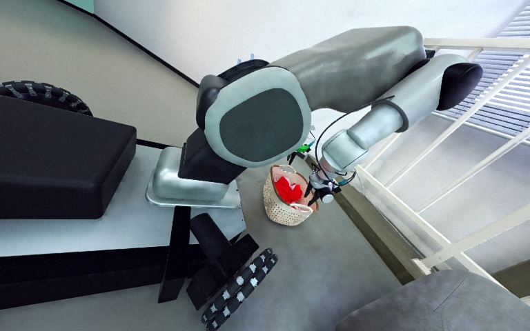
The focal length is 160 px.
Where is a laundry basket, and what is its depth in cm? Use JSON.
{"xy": [275, 196], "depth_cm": 66.9}
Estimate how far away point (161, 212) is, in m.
0.397
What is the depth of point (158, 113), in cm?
102.6
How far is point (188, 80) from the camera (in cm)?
192.8
